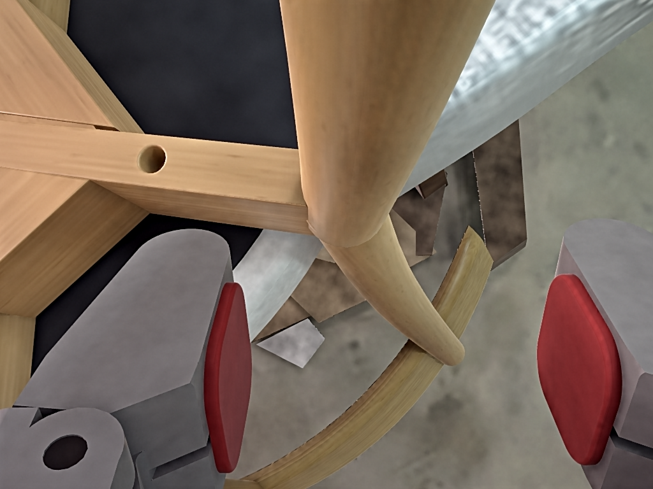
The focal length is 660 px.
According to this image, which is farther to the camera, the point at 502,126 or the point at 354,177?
the point at 502,126

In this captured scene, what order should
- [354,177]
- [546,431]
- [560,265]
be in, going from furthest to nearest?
[546,431]
[354,177]
[560,265]

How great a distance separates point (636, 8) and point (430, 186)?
682 millimetres

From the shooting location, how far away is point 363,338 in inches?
44.17

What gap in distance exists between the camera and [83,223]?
322 mm

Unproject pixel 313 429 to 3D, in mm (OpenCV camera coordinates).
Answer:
(-22, 311, 1111)

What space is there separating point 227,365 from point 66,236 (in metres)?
0.231

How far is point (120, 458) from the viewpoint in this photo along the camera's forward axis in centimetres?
9.1

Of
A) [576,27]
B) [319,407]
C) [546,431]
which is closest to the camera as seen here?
[576,27]

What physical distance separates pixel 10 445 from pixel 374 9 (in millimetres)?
79

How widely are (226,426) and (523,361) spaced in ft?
3.291

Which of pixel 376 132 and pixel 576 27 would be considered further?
pixel 576 27

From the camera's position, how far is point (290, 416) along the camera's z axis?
1.125 meters

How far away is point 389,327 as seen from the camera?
111.5cm

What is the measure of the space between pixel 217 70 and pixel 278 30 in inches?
1.58

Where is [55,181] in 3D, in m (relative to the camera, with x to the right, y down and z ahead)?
(-0.125, -0.029, 0.304)

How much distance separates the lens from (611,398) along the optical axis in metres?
0.110

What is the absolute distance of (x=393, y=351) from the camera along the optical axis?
1105 millimetres

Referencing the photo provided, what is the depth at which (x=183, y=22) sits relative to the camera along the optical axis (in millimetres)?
382

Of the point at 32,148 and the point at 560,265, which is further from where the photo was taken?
the point at 32,148

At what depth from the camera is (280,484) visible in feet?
1.990

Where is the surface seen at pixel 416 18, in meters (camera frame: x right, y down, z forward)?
(0.013, -0.032, 0.093)

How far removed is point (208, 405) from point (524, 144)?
1.090 m
